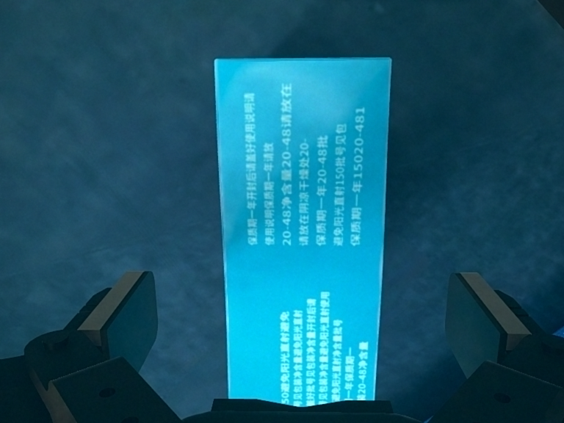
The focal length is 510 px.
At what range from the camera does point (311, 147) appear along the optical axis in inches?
5.98

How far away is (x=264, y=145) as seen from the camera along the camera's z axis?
0.500 feet

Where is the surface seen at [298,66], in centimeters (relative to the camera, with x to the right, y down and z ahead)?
(0.5, -4.2, 14.6)

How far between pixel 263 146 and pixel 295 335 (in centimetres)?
6.5

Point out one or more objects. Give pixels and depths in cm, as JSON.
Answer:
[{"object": "blue cookie box", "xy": [288, 224], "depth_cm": 15.9}]

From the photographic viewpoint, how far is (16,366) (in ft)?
0.34

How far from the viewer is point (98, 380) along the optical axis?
3.29 inches

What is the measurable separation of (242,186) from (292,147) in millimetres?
20

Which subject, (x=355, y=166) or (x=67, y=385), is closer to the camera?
(x=67, y=385)

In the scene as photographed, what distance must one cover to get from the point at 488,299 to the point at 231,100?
89 millimetres

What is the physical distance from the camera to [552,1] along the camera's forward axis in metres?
0.55

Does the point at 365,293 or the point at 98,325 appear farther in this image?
the point at 365,293

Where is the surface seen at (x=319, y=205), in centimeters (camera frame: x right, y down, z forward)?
(1.2, -0.2, 15.7)

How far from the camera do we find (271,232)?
0.525ft

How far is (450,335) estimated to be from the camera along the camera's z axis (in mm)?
144

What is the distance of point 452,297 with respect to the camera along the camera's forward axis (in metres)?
0.14

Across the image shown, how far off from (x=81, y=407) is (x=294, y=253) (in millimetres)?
93
